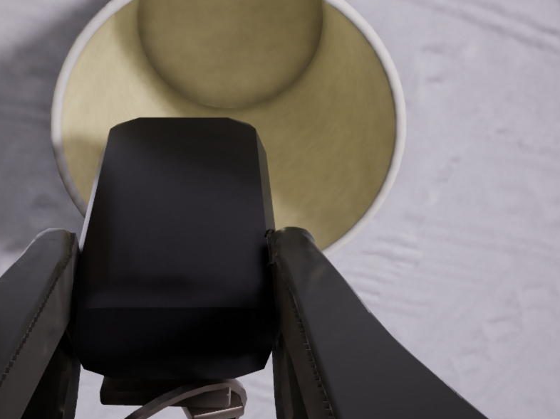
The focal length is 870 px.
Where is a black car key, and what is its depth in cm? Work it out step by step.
Position in the image: (200, 306)
Opposite edges: (71, 297), (274, 297)
Size in pixels = 274 - 71 = 203 px
True size ≈ 2.6 cm
Depth = focal length * true size / size in pixels = 870 * 2.6 / 203 = 11.1 cm
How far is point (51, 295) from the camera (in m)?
0.103
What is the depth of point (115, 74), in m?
0.218
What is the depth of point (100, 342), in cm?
11.1
